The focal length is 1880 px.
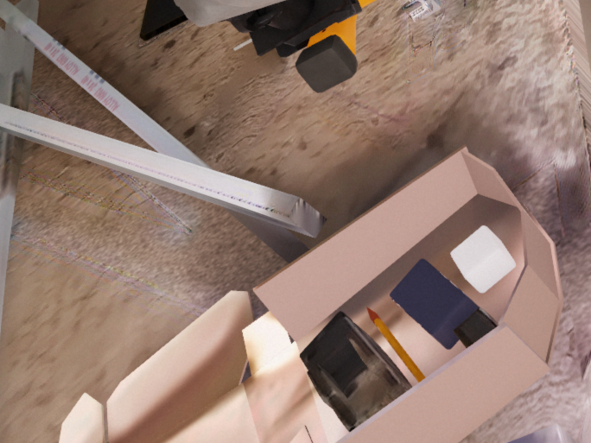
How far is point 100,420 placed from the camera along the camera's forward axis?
1890 millimetres

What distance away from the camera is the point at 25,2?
264.1cm

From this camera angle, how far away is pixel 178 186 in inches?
77.81

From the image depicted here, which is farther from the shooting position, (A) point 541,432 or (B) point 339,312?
(B) point 339,312

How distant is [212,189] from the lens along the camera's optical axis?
1889mm

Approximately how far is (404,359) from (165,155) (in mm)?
450

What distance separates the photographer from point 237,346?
1.82 meters

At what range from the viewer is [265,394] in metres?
1.77

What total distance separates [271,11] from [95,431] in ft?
1.56

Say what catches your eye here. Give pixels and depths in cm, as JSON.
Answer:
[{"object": "long grey aluminium profile", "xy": [287, 210], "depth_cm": 177.9}]

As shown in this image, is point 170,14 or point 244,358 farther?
point 170,14

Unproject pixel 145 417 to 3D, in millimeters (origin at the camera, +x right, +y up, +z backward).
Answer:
(-148, -194, -1858)

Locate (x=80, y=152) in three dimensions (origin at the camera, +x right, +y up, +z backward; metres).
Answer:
(-0.245, 0.079, -2.154)

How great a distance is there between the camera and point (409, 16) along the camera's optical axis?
195.5 cm

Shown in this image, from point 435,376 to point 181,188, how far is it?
0.55m

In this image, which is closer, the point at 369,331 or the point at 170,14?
the point at 369,331

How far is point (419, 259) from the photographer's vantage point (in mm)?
1736

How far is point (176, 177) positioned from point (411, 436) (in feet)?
1.68
